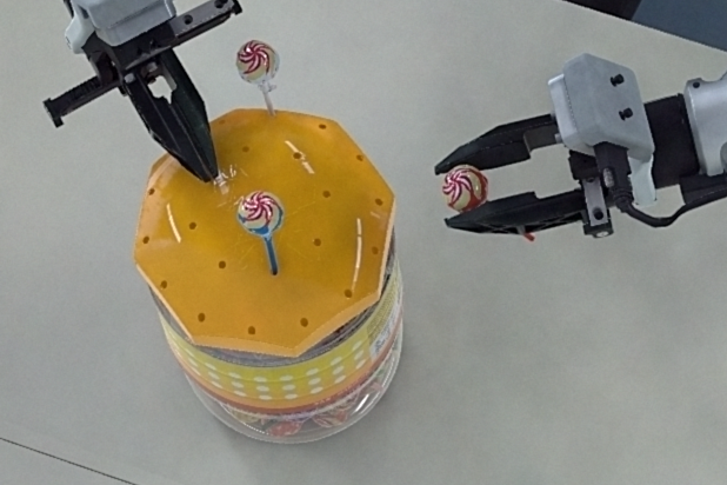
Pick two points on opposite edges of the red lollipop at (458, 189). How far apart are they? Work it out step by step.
Actual span ≈ 2.6 cm
Edges: (443, 196), (486, 177)
Span in the image = sqrt((486 - 443)^2 + (196 - 177)^2) = 47 px
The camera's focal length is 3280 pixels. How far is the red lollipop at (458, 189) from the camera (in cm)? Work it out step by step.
Depth = focal length * actual span / span in the image = 3280 * 2.6 / 47 = 181.4 cm
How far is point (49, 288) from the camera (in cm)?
208.2
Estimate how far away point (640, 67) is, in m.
2.119
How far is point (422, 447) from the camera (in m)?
2.032
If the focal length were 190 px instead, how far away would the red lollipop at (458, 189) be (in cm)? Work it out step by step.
Depth = focal length * actual span / span in the image = 190 * 2.6 / 47 = 10.5 cm
